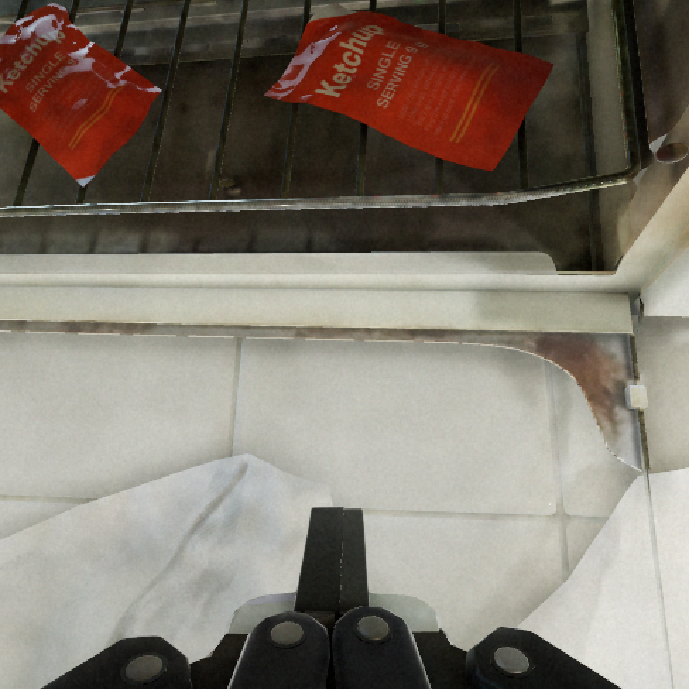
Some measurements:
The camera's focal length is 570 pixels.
does the spot at pixel (x=465, y=321) sit further than 20cm away from the lens
(1) Yes
(2) No
=> (2) No
Find the real distance, not the image one, between the spot at pixel (x=580, y=134) and the spot at pixel (x=521, y=150).
(1) 55.9cm
(2) 27.3cm
(3) 13.3cm
(4) 6.5cm
=> (4) 6.5cm
whats closer to the camera the spot at pixel (x=521, y=150) or the spot at pixel (x=580, y=134)
(1) the spot at pixel (x=580, y=134)
(2) the spot at pixel (x=521, y=150)
=> (2) the spot at pixel (x=521, y=150)
